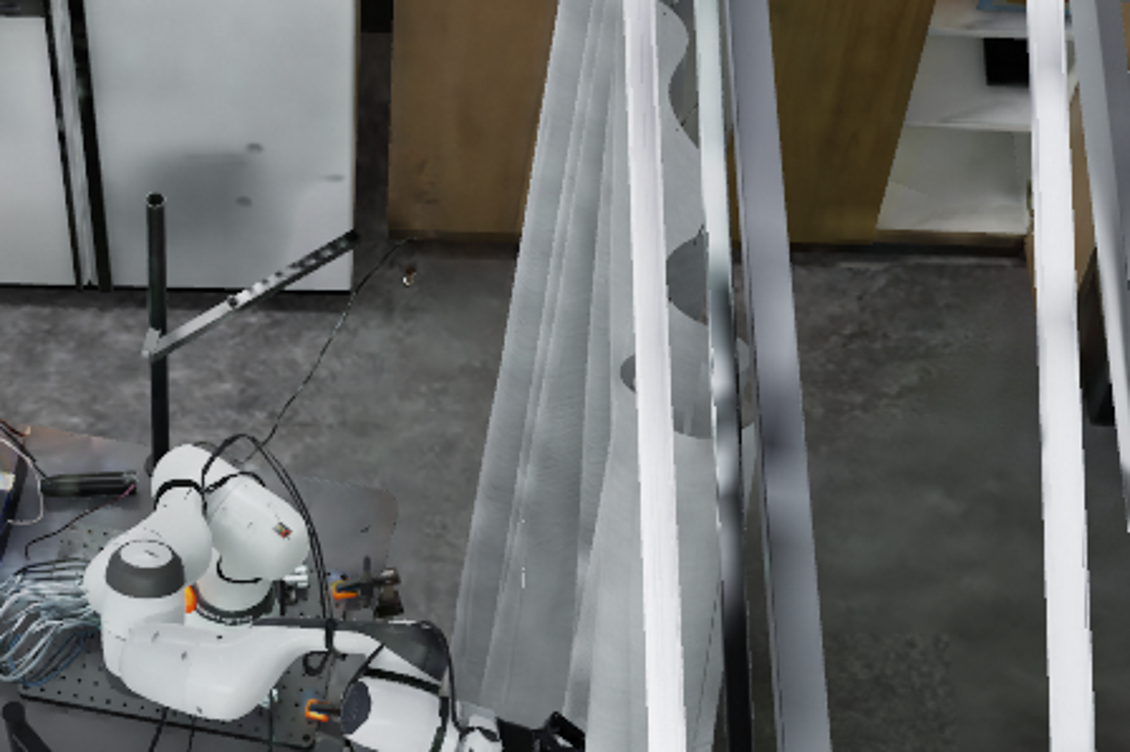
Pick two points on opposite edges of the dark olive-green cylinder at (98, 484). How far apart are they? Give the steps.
Physical size ≈ 15.0 cm
Opposite edges: (40, 486), (135, 483)
Size in pixels = √((135 − 40)² + (486 − 483)²) = 95 px
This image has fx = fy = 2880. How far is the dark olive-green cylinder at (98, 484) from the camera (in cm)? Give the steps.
Distance from the camera = focal length × physical size ÷ size in pixels = 2880 × 15.0 ÷ 95 = 454.7 cm
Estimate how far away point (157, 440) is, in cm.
449.1
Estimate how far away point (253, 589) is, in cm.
419.7
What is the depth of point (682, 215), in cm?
321.3
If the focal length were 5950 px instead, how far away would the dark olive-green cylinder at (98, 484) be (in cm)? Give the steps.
Distance from the camera = focal length × physical size ÷ size in pixels = 5950 × 15.0 ÷ 95 = 939.5 cm
